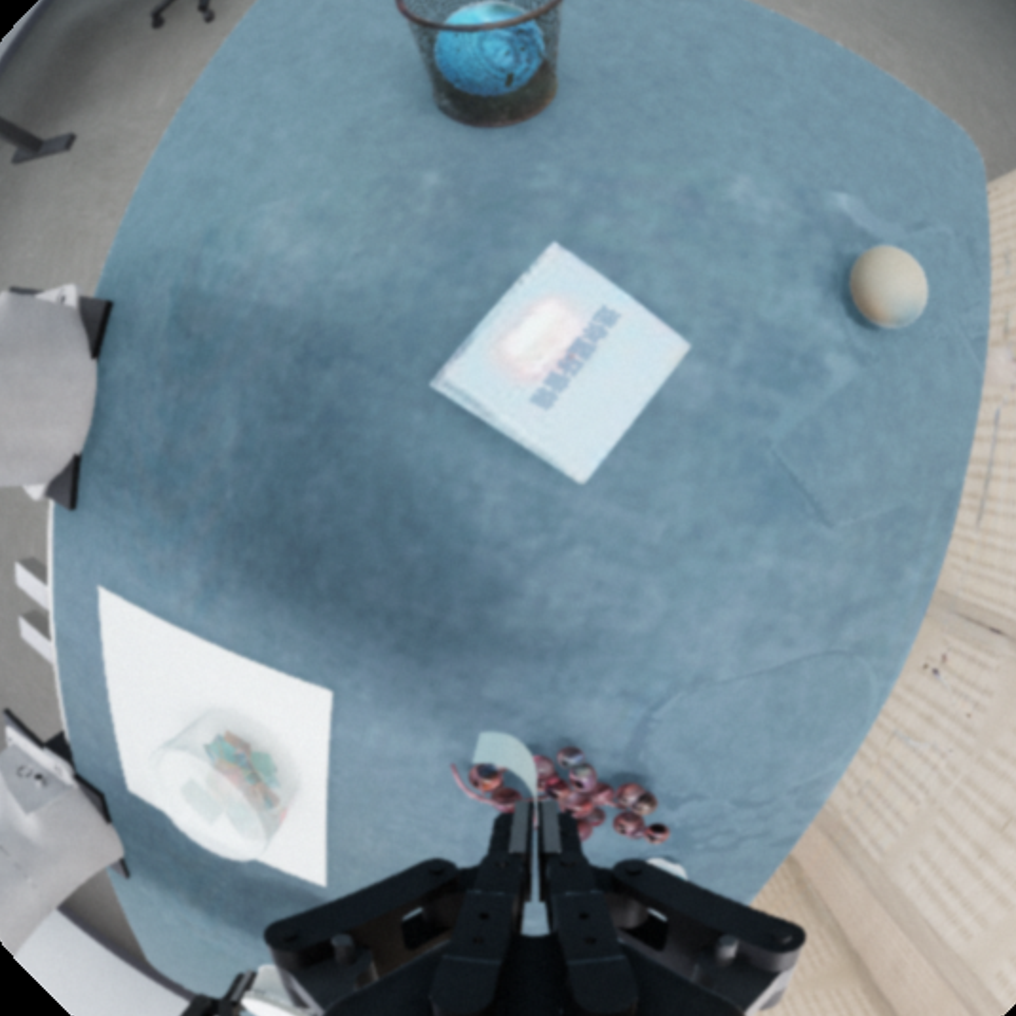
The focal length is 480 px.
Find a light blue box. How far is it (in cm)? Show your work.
Location: (549, 348)
Edge pixels: (492, 311), (633, 421)
Size in pixels = sqrt((633 - 492)^2 + (421 - 311)^2) = 179 px
Real size: about 7.0 cm
Distance from the camera = focal length * real size / size in pixels = 480 * 7.0 / 179 = 18.8 cm
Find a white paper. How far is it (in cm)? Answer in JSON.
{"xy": [164, 682], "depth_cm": 28.0}
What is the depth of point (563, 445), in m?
0.185
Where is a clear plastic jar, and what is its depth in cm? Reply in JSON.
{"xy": [245, 741], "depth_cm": 25.7}
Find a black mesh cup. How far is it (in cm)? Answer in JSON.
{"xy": [534, 107], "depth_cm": 23.6}
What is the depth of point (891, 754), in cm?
69.0
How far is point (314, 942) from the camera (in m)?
0.066
